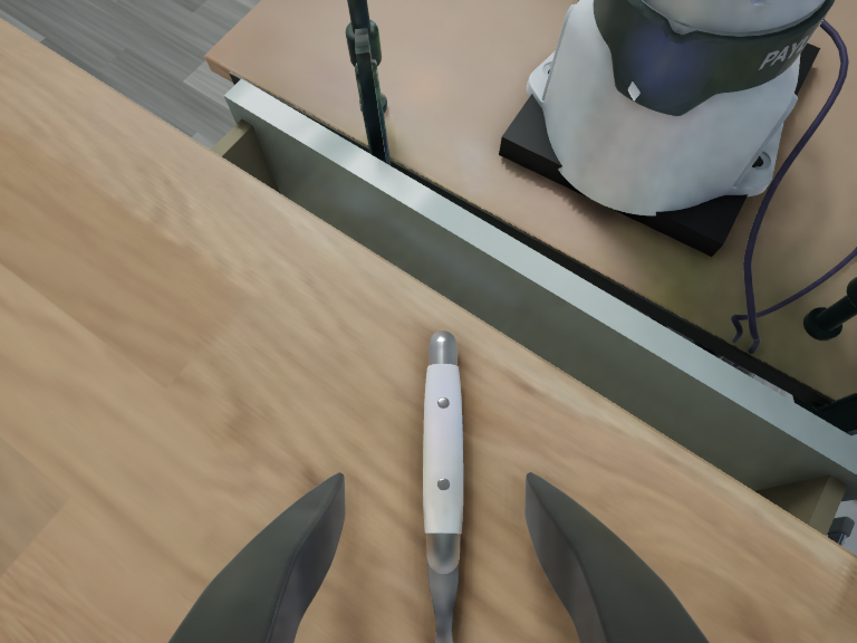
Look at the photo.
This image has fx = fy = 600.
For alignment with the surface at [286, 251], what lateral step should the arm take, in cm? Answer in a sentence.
Lining my fingers up with the surface at [286, 251] takes a sideways move of 6.4 centimetres to the left.

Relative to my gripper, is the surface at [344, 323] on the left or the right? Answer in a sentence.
Compared with the jaws, the surface at [344, 323] is off to the left.

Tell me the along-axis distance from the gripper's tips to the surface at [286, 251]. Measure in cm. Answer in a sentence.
The remaining forward travel before the fingers are even with the surface at [286, 251] is 7.1 centimetres.

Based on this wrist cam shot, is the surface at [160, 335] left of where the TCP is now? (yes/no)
yes

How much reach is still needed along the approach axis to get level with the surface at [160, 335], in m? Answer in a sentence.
In the gripper's forward direction, the gap from the tips to the surface at [160, 335] measures 0.051 metres.

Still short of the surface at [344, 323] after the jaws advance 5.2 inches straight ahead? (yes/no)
no

